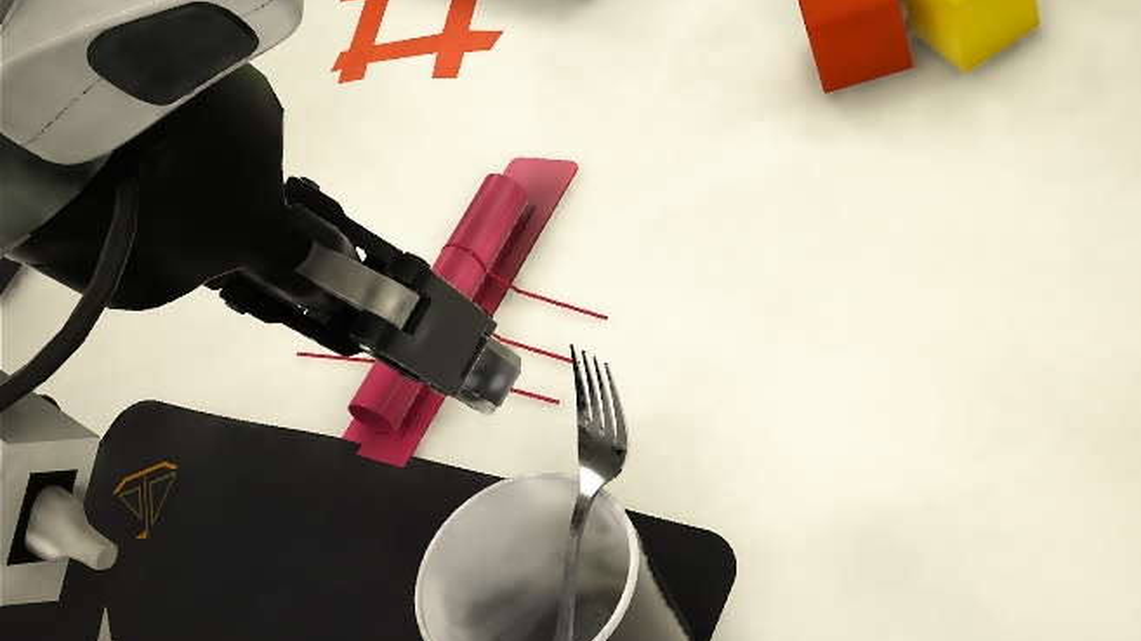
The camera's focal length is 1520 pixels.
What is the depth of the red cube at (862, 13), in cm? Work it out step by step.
Real size: about 5.0 cm
Endpoints: (805, 30), (901, 3)
Size in pixels = sqrt((901 - 805)^2 + (30 - 3)^2) = 100 px
Depth = focal length * real size / size in pixels = 1520 * 5.0 / 100 = 76.0 cm
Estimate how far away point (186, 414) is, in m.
0.807
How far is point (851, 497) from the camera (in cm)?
66.4
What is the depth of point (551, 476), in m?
0.586
